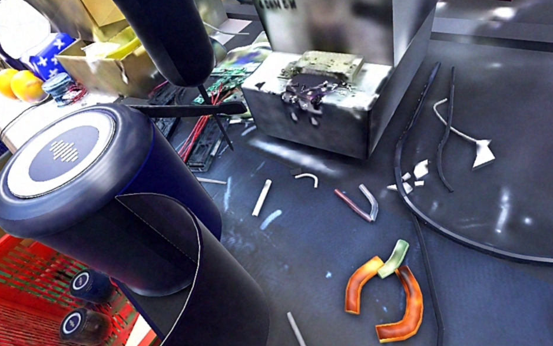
Seen from the camera, of the curved orange tube at column 413, row 304 and the dark round speaker at column 95, row 179 the further one is the curved orange tube.
When the crated speaker at column 86, row 281 and the spot at column 326, row 342 are compared by distance to the camera, the closer is the spot at column 326, row 342.
The front-to-back separation from the spot at column 277, row 194 back to the spot at column 90, row 2 is 14.3 cm.
The distance between the lens and the black tool handle at column 183, row 38 is 14.6 cm.
From the viewpoint of this photo, the red plastic crate at column 9, row 298 is 98.9 cm away.
Relative to the camera, the spot at column 113, row 235 sits at a depth of 17.9 cm.
